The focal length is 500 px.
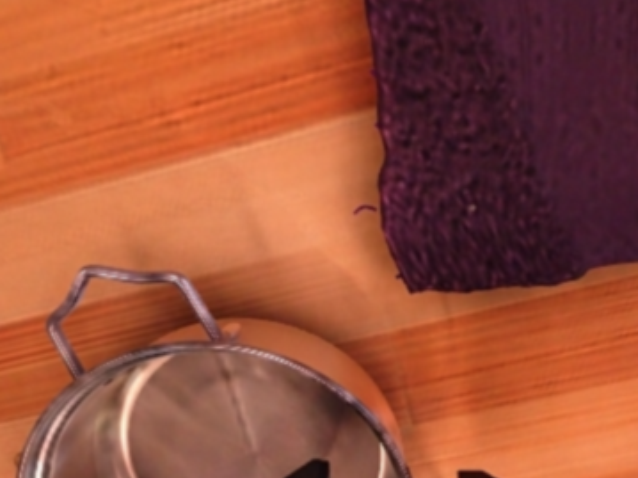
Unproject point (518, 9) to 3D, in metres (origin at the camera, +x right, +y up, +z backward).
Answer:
(0.043, 0.049, -0.101)

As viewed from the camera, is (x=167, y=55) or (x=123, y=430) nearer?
(x=167, y=55)

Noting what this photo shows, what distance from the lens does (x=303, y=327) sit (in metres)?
0.14

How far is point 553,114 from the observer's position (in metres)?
0.10

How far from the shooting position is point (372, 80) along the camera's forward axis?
121 mm

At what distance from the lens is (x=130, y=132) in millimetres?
135

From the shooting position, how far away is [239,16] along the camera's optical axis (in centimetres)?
12.3

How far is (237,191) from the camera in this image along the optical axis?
0.13 metres

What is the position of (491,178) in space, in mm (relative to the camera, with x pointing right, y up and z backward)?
(40, 14, -110)

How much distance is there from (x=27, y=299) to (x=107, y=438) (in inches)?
1.80

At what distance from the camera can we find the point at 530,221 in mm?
110

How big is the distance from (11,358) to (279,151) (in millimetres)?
101

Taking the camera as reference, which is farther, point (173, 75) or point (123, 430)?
point (123, 430)

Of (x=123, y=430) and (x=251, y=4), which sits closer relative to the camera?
(x=251, y=4)

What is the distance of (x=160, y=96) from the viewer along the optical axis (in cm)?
13.1

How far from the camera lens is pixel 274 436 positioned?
149mm

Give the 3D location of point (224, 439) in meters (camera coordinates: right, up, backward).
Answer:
(-0.026, -0.059, -0.152)

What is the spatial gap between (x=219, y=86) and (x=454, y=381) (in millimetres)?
101

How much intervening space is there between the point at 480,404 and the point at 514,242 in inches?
2.12

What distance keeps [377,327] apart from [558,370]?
0.172ft

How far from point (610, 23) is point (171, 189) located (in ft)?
0.37
